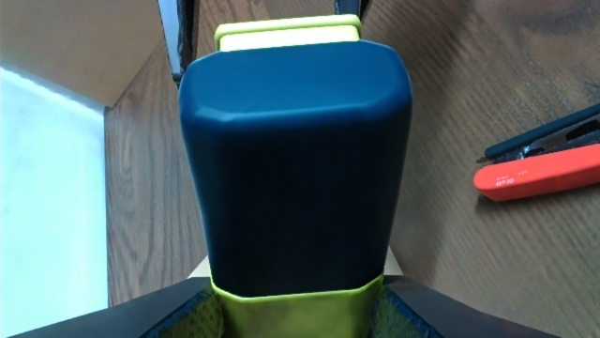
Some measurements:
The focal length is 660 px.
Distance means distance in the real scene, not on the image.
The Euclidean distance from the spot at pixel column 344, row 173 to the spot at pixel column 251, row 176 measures 0.010m.
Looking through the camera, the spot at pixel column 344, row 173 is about 0.070m away.
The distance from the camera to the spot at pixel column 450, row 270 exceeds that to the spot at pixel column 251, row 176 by 0.350m.
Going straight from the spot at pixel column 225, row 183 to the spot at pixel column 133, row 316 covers 0.016m.
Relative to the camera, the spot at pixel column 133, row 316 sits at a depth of 0.067m.
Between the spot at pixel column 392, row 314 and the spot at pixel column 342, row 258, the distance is 0.009m.
